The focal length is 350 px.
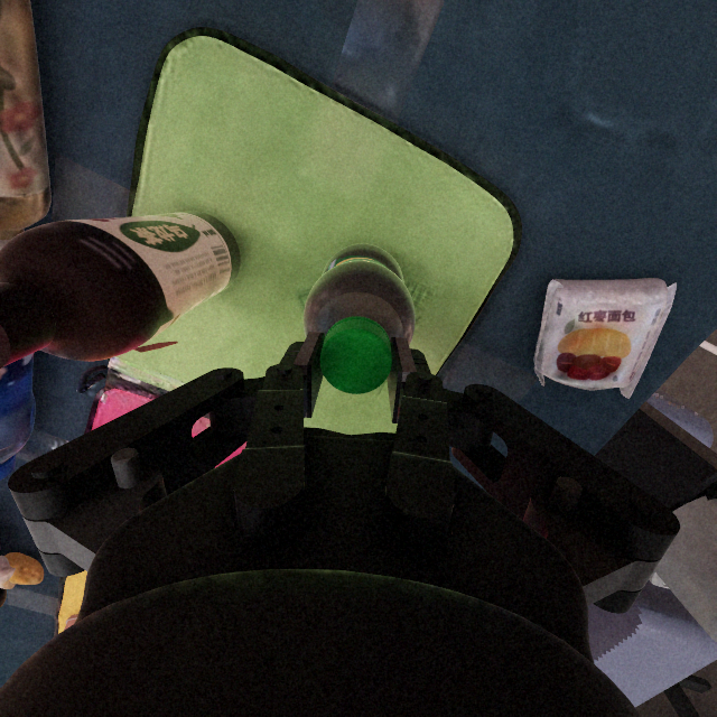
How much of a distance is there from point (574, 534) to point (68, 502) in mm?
103

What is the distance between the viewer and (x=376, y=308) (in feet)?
0.531

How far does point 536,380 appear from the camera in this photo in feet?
1.109

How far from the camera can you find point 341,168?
0.263 m

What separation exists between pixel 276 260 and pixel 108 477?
243 millimetres

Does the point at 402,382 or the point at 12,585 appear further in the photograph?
the point at 12,585

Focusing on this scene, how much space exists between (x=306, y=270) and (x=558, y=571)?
0.897ft

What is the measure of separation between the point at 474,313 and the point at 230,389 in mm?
252

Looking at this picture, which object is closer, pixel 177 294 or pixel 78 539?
pixel 78 539

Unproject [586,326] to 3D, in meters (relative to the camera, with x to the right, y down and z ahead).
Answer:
(0.187, -0.026, 0.286)

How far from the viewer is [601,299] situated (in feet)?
0.922

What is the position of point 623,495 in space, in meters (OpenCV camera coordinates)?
(0.056, 0.029, 0.073)

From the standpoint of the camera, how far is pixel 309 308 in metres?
0.174

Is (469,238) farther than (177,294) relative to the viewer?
Yes

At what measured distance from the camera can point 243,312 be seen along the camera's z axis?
0.313 m

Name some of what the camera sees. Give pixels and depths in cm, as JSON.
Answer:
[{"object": "dark brown bottle", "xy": [99, 287], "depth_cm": 14.9}, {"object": "white snack packet", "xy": [611, 340], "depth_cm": 29.0}]

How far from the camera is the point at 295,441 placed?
7.5cm

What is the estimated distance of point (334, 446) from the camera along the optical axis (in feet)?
0.275
